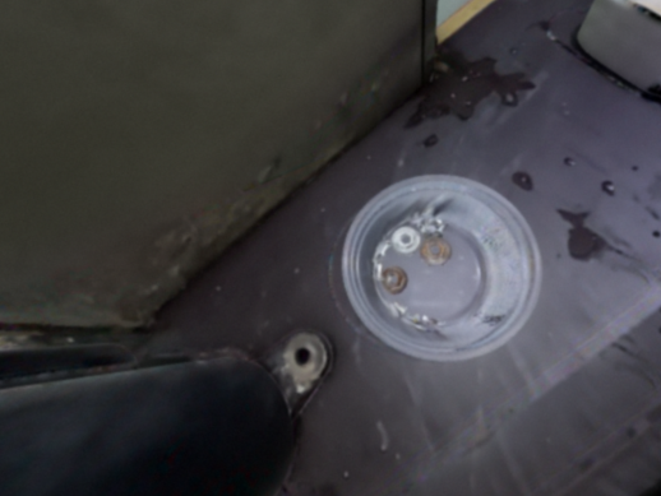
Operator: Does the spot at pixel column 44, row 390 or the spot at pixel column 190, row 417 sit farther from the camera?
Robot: the spot at pixel column 190, row 417
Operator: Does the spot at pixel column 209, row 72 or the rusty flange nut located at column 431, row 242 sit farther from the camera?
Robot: the rusty flange nut located at column 431, row 242
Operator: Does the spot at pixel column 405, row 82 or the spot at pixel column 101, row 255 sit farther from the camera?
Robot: the spot at pixel column 405, row 82
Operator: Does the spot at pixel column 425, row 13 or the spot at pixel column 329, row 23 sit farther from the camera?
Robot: the spot at pixel column 425, row 13
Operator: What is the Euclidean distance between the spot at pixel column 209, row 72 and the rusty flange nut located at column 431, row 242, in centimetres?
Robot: 16.7cm
